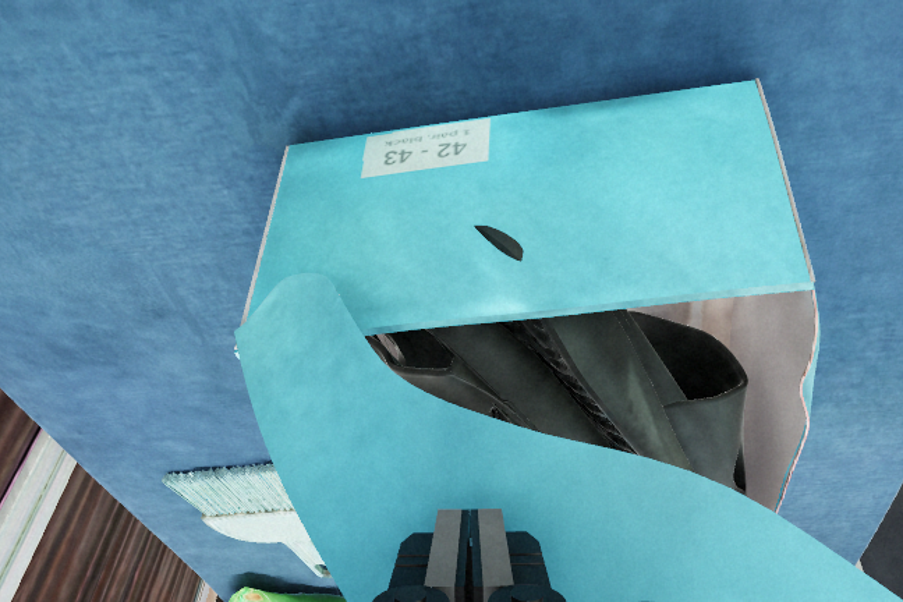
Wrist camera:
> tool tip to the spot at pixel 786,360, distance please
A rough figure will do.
19 centimetres
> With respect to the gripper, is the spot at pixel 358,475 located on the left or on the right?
left
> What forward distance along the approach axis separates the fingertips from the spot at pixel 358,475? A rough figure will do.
4 centimetres
